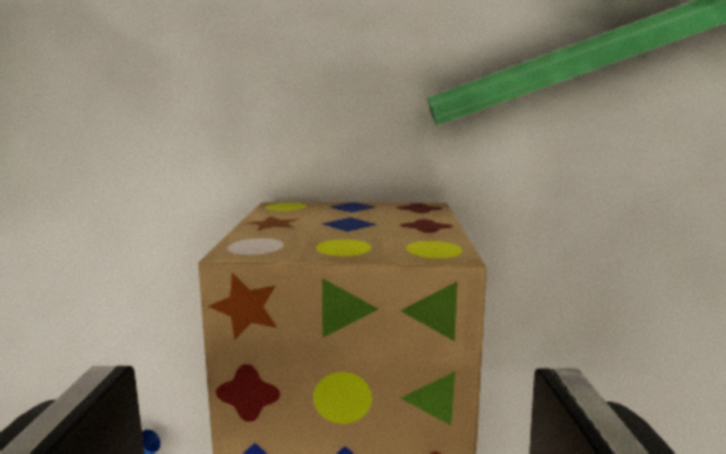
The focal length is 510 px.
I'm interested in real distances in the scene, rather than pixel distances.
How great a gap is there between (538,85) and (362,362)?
0.081m

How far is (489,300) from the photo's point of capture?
15.1 centimetres

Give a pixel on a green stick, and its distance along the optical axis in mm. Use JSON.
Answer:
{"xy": [628, 37], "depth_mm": 122}

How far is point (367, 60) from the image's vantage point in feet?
0.439

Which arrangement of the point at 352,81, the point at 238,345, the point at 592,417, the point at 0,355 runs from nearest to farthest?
the point at 592,417, the point at 238,345, the point at 352,81, the point at 0,355

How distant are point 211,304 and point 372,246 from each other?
33 millimetres

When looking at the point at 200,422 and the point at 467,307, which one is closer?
the point at 467,307

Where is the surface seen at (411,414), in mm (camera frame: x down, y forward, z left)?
(37, 99, -10)

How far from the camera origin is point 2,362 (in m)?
0.158

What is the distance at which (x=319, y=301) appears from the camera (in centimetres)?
9.4

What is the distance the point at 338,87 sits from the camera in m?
0.136

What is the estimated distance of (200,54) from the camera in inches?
5.27

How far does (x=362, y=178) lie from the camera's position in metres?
0.142

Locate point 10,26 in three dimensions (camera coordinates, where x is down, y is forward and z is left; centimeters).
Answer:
(-5.3, 13.3, 9.3)

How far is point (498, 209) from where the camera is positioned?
14.3 centimetres

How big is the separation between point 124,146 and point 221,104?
3.0 cm

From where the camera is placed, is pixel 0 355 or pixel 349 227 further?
pixel 0 355

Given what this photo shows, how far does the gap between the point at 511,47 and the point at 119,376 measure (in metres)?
0.117
